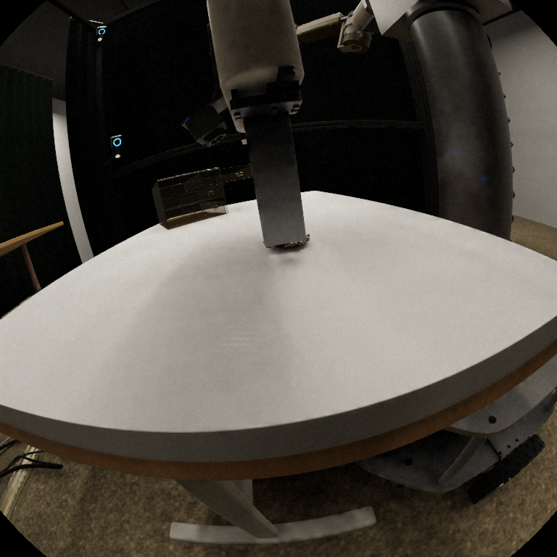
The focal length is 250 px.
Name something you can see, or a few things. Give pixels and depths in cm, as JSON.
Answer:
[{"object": "clear brown box", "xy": [205, 202], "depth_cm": 47.8}]

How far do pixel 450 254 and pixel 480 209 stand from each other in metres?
0.30

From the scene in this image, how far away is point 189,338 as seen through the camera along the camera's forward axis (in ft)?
0.31

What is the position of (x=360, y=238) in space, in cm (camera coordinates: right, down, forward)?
(6.5, -3.2, 18.7)

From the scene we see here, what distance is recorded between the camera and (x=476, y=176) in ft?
0.95

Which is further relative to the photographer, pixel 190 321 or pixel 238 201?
pixel 238 201

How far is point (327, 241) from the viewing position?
0.625 ft

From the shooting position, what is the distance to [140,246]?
344mm

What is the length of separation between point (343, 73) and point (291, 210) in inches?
74.77

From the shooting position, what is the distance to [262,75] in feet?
0.31

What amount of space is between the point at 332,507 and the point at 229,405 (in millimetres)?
595

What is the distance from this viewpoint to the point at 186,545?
0.986 feet

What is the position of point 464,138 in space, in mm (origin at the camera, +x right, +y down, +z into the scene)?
(300, -225, 279)

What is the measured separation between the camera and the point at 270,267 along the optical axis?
155 millimetres

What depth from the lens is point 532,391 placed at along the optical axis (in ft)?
0.62

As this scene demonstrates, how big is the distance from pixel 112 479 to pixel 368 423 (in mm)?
850

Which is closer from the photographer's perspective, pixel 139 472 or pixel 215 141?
pixel 139 472

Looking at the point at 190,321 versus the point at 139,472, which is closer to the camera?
the point at 139,472
